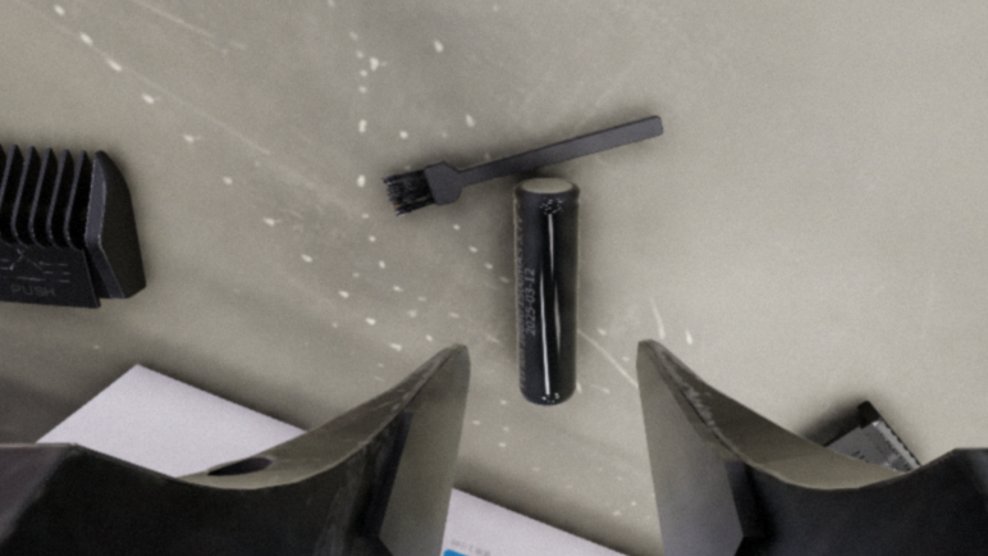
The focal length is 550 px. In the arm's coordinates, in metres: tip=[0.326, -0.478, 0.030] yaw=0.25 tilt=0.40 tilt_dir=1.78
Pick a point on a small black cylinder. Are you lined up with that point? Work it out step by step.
Small black cylinder: at (536, 287)
Going straight down, the gripper lands at: (552, 312)
Offset right in the image: about -0.004 m
Offset up in the image: about 0.007 m
Image right, in the arm's axes = (cos(yaw), sin(yaw)) = (cos(0.25), sin(0.25)) = (0.969, 0.247)
Image up, in the arm's axes = (-sin(yaw), cos(yaw)) = (-0.247, 0.969)
Move = offset right * image right + offset up * image up = -0.004 * (0.969, 0.247) + 0.007 * (-0.247, 0.969) = (-0.006, 0.006) m
Target = tip + move = (0.326, -0.478) + (-0.006, 0.006) = (0.320, -0.472) m
Length of the move = sqrt((-0.006)^2 + 0.006^2) = 0.008 m
Lined up (within 0.02 m)? 0.008 < 0.02, so yes
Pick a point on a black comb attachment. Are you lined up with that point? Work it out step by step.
Black comb attachment: at (54, 269)
Going straight down, the gripper lands at: (552, 312)
Offset right in the image: about -0.140 m
Offset up in the image: about 0.011 m
Image right, in the arm's axes = (cos(yaw), sin(yaw)) = (cos(0.25), sin(0.25)) = (0.969, 0.247)
Image up, in the arm's axes = (-sin(yaw), cos(yaw)) = (-0.247, 0.969)
Move = offset right * image right + offset up * image up = -0.140 * (0.969, 0.247) + 0.011 * (-0.247, 0.969) = (-0.138, -0.024) m
Target = tip + move = (0.326, -0.478) + (-0.138, -0.024) = (0.188, -0.502) m
Length of the move = sqrt((-0.138)^2 + (-0.024)^2) = 0.140 m
Lined up (within 0.02 m)? 0.140 >= 0.02, so no
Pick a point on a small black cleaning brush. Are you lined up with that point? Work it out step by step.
Small black cleaning brush: at (447, 181)
Going straight down, the gripper lands at: (552, 312)
Offset right in the image: about -0.030 m
Offset up in the image: about 0.033 m
Image right, in the arm's axes = (cos(yaw), sin(yaw)) = (cos(0.25), sin(0.25)) = (0.969, 0.247)
Image up, in the arm's axes = (-sin(yaw), cos(yaw)) = (-0.247, 0.969)
Move = offset right * image right + offset up * image up = -0.030 * (0.969, 0.247) + 0.033 * (-0.247, 0.969) = (-0.037, 0.025) m
Target = tip + move = (0.326, -0.478) + (-0.037, 0.025) = (0.289, -0.453) m
Length of the move = sqrt((-0.037)^2 + 0.025^2) = 0.045 m
Lined up (within 0.02 m)? 0.045 >= 0.02, so no
